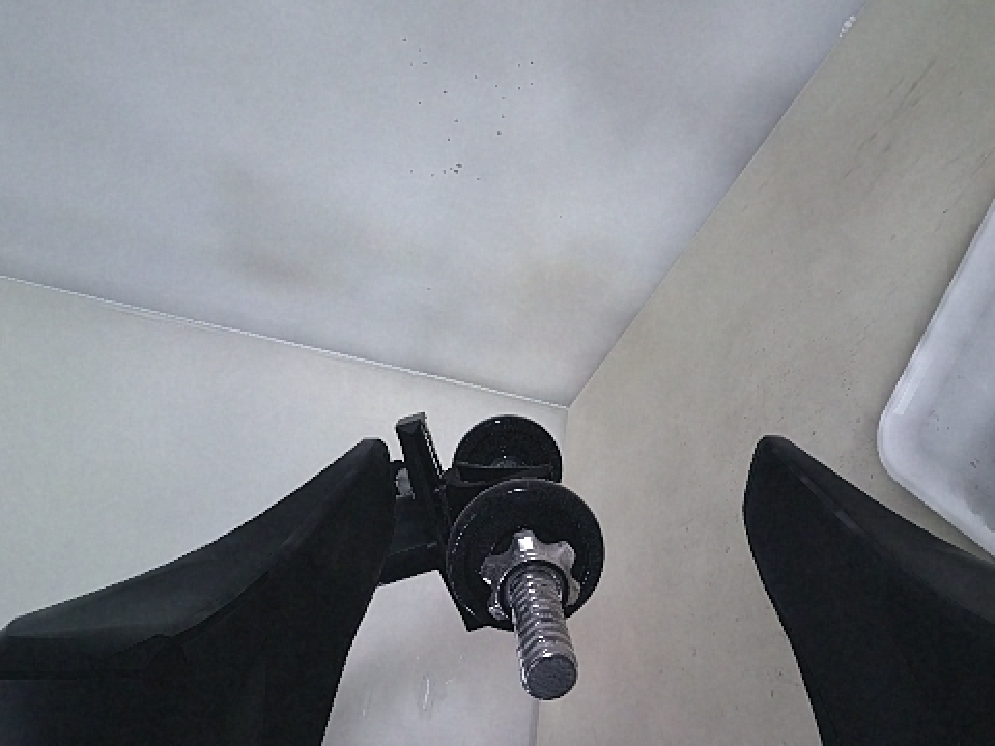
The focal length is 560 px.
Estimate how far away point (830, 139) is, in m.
0.495
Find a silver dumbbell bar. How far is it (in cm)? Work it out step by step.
Pixel: (531, 610)
Endpoints: (516, 638), (567, 631)
Apparent size = √((567 - 516)² + (638 - 631)²) = 51 px
Physical size ≈ 2.3 cm
Distance from the camera = focal length × physical size / apparent size = 560 × 2.3 / 51 = 25.3 cm
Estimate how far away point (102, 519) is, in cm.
87.0
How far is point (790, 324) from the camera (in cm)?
48.8
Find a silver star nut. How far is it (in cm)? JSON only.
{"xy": [562, 558], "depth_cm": 29.6}
